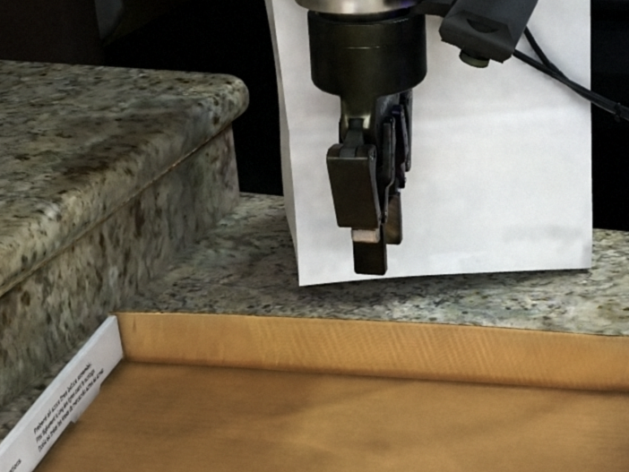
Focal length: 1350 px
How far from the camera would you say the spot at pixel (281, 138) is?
114.7 centimeters
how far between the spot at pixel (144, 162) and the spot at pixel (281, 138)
13.2 centimeters
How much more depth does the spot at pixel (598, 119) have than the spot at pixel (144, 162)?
84.9 centimeters
